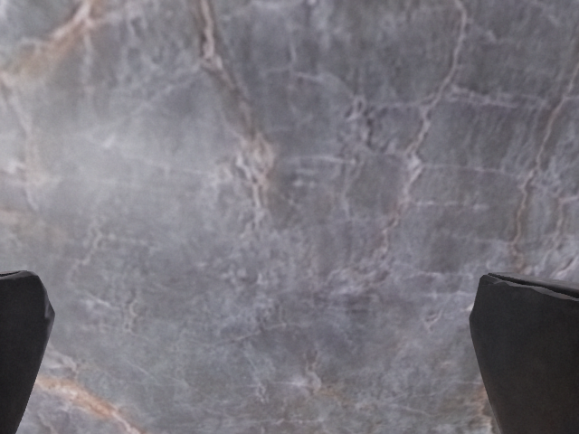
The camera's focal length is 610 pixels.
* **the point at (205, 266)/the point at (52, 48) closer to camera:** The point at (52, 48)
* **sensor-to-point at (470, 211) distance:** 16.6 centimetres
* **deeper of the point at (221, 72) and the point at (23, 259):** The point at (23, 259)
